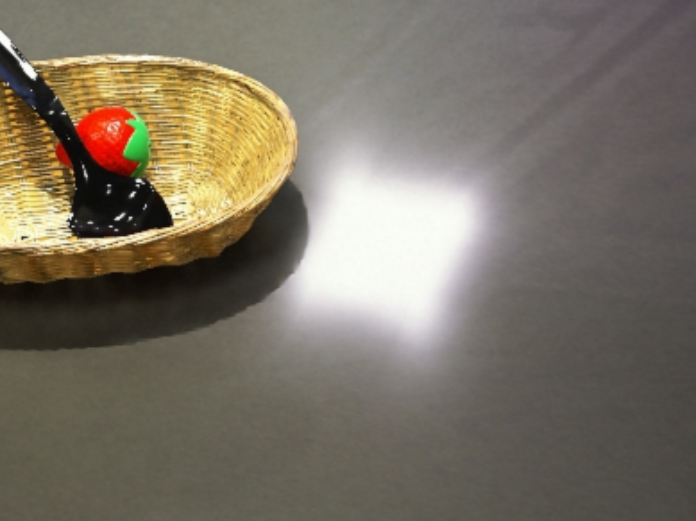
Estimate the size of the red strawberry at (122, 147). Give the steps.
Real size ~ 4.3 cm
Opposite edges: (98, 109), (141, 175)
Apparent size = sqrt((141 - 98)**2 + (175 - 109)**2) = 79 px
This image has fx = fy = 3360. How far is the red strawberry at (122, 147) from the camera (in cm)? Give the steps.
Distance from the camera = focal length * real size / apparent size = 3360 * 4.3 / 79 = 182.9 cm
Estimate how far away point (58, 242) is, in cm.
172.8
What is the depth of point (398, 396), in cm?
171.5
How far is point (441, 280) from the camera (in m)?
1.775
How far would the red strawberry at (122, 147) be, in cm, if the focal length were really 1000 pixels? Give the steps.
Distance from the camera = focal length * real size / apparent size = 1000 * 4.3 / 79 = 54.4 cm
